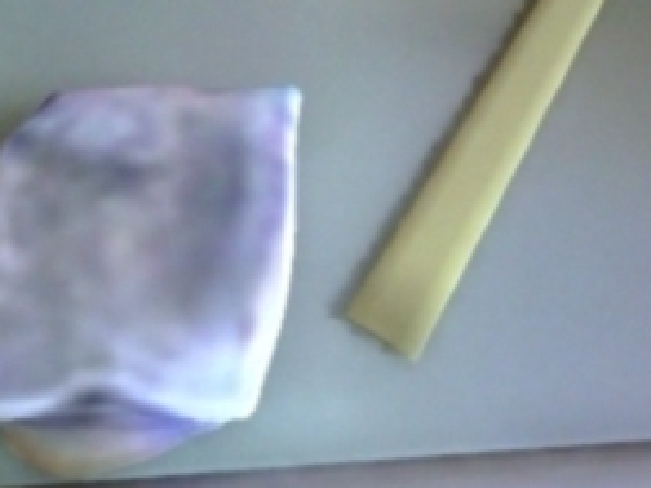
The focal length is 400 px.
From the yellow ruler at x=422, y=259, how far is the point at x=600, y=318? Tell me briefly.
The distance of the yellow ruler at x=422, y=259 from the point at x=600, y=318 is about 6.1 cm.
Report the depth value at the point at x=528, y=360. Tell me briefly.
Relative to the camera, the point at x=528, y=360 sits at a depth of 15.8 cm.
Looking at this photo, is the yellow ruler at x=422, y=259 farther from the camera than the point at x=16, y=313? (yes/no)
yes
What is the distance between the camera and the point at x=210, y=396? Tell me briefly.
The distance between the lens and the point at x=210, y=396 is 9.6 cm.
